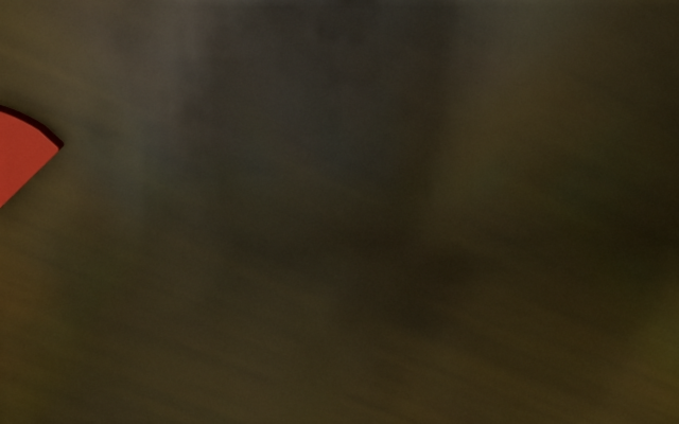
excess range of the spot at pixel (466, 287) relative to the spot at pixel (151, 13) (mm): 23
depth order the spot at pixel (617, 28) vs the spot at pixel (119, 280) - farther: spot at pixel (119, 280)
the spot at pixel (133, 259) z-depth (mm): 159
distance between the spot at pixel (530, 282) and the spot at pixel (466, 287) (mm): 14
